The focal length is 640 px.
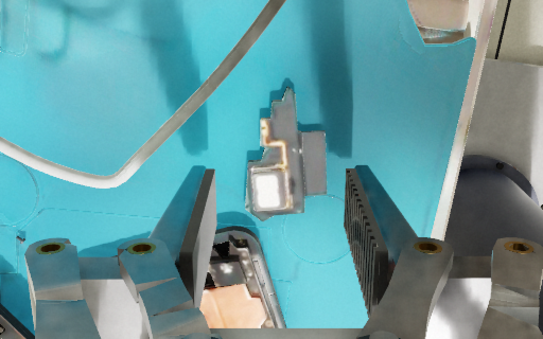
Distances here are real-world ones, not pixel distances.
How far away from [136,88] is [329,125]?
6.8 centimetres

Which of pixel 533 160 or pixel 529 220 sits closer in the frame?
pixel 529 220

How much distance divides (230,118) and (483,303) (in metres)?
0.12

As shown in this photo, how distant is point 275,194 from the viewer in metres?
0.22

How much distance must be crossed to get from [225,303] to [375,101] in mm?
90

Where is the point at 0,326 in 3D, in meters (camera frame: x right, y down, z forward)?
(-0.097, 0.056, 0.229)

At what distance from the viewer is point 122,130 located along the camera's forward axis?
0.22 meters

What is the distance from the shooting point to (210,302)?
9.17 inches

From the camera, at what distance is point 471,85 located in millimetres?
242

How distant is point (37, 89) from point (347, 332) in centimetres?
15.2

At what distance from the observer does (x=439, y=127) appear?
222 mm

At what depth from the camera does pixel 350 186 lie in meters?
0.19

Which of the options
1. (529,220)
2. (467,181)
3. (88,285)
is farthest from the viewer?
(467,181)

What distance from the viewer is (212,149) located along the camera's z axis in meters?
0.23

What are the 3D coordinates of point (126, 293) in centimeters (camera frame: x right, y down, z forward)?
(-3.0, 2.6, 13.3)

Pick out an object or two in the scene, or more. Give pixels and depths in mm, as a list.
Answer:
- grey lamp cord (260, 25): 164 mm
- dark grey phone component (301, 152): 221 mm

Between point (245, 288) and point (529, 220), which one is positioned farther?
point (529, 220)

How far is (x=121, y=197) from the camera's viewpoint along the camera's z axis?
0.759ft
